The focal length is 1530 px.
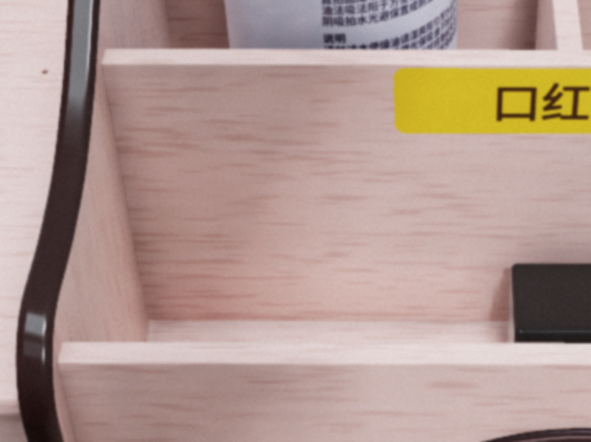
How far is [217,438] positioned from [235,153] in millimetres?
58

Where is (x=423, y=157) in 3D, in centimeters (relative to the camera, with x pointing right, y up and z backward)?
(2.3, 1.1, -27.2)

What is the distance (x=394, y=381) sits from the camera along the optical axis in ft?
0.75

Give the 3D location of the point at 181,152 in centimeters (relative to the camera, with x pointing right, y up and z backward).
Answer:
(-2.0, 1.2, -27.5)

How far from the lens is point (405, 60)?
0.853ft

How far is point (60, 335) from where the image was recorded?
234 mm

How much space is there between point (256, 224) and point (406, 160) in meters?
0.03

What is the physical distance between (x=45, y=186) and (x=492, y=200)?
0.259ft

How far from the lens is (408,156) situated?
272mm

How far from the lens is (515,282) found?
0.28m

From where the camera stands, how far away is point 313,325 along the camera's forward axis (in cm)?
29.8

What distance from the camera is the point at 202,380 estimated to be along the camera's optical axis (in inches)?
9.09

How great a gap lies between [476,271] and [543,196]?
0.02 meters

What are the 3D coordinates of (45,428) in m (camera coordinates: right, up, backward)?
(-0.037, -0.031, -0.231)

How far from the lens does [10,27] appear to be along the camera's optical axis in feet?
1.02

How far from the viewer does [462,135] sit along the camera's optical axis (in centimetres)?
26.8

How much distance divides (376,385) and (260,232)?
0.207 ft

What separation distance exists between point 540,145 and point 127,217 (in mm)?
76
